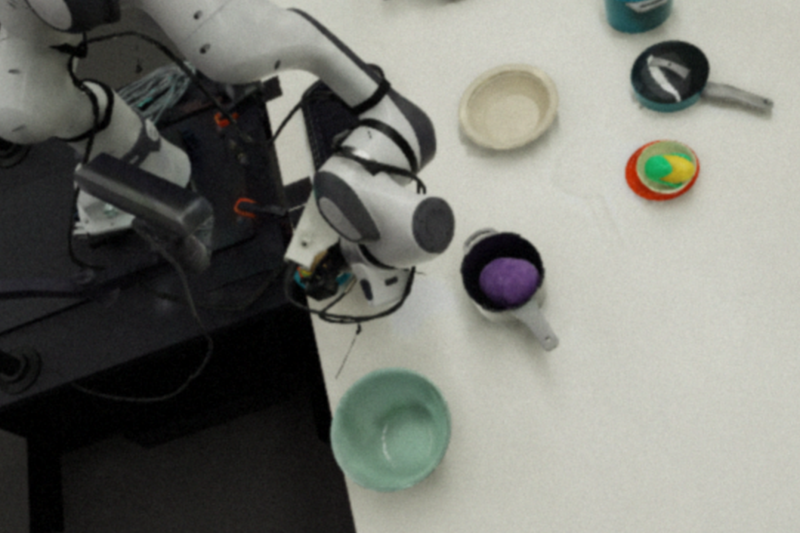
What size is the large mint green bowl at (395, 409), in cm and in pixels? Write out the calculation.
Physical size ≈ 16.9 cm
Edge pixels: (391, 367), (391, 493)
Size in the image = 493 − 367 = 126 px
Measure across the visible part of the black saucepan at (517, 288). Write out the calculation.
Physical size ≈ 11.6 cm
Edge pixels: (470, 298), (546, 283)
Size in the image = √((546 − 470)² + (298 − 283)²) = 77 px
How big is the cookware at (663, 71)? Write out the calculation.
Physical size ≈ 11.2 cm
Edge pixels: (631, 71), (709, 71)
Size in the image = 709 − 631 = 78 px
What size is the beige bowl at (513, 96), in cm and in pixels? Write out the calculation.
Physical size ≈ 15.6 cm
Edge pixels: (458, 106), (557, 106)
Size in the image = 557 − 458 = 99 px
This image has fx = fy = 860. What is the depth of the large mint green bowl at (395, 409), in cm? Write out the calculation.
Distance = focal length × physical size ÷ size in the image = 860 × 16.9 ÷ 126 = 115.3 cm
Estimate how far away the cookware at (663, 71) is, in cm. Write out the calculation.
Distance = focal length × physical size ÷ size in the image = 860 × 11.2 ÷ 78 = 123.5 cm
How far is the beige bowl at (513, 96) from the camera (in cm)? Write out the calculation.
Distance = focal length × physical size ÷ size in the image = 860 × 15.6 ÷ 99 = 135.5 cm
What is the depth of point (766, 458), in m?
1.065
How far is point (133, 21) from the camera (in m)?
2.901
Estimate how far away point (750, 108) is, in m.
1.260
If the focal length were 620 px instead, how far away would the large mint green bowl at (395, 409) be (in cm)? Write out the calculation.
Distance = focal length × physical size ÷ size in the image = 620 × 16.9 ÷ 126 = 83.2 cm
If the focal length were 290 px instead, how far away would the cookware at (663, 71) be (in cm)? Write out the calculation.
Distance = focal length × physical size ÷ size in the image = 290 × 11.2 ÷ 78 = 41.6 cm
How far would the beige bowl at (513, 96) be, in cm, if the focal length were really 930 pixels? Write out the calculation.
Distance = focal length × physical size ÷ size in the image = 930 × 15.6 ÷ 99 = 146.5 cm
